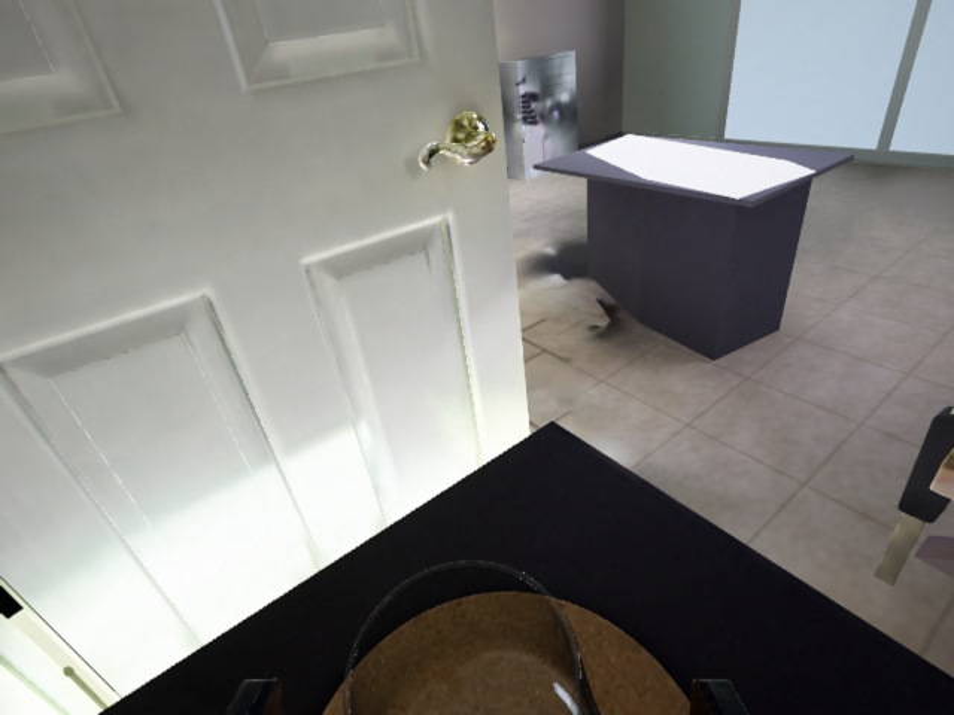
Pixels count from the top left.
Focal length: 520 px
What is the distance between the camera and pixel (125, 706) (m)?
Answer:
0.272 m
If you want to line up with pixel (766, 612), is it a left or a right move?
Answer:
right
Tell me whether pixel (125, 706) sits left of the fingers. (yes/no)
Answer:
yes
my fingertips and pixel (723, 599): how far apart (m)?
Answer:
0.214 m
How far in front of the end effector tip, along its axis, is pixel (766, 612) (m)?
Answer:
0.135 m
How far above or below the gripper's pointing line does pixel (125, 706) sit in the in-hand camera (m)?
Answer:
down by 0.138 m
